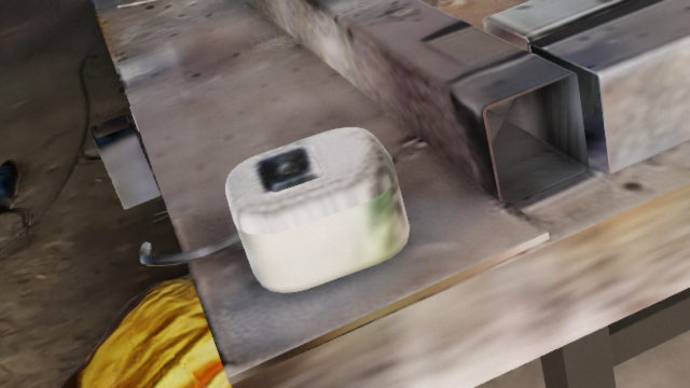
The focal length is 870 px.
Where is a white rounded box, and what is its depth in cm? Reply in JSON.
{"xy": [309, 207], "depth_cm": 28.9}
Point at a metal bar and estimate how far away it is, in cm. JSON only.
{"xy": [479, 118], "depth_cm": 31.2}
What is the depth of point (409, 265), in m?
0.304
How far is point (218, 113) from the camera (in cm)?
47.4
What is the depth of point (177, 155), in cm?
43.8
